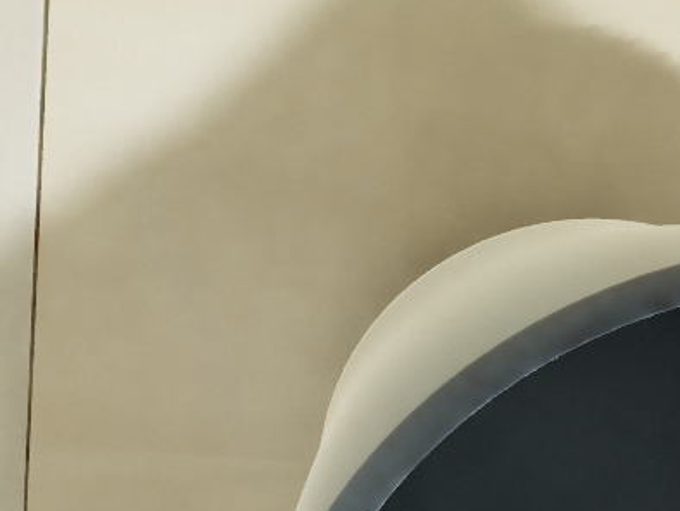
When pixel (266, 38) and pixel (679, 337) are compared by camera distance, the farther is pixel (266, 38).
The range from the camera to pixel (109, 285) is nineteen centimetres.
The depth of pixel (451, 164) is nineteen centimetres.
